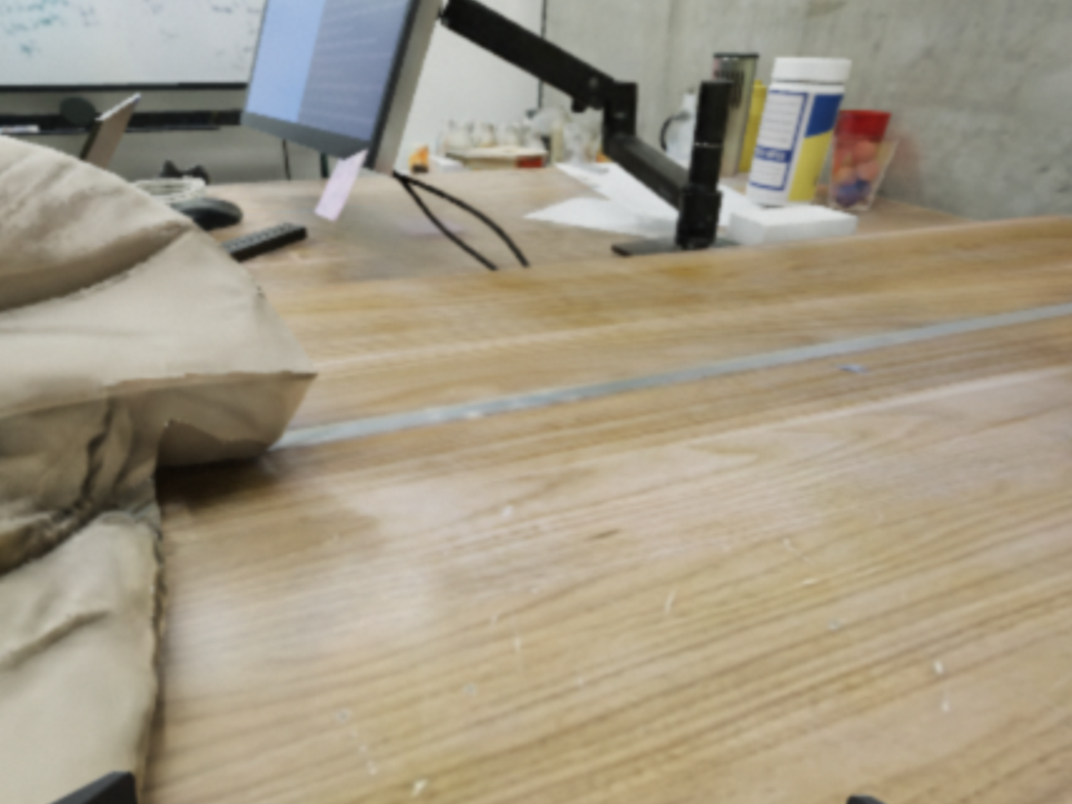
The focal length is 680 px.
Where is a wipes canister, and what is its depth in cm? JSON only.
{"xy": [802, 136], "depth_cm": 103.6}
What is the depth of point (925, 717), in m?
0.235
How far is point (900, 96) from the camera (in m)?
1.120
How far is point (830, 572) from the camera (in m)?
0.298
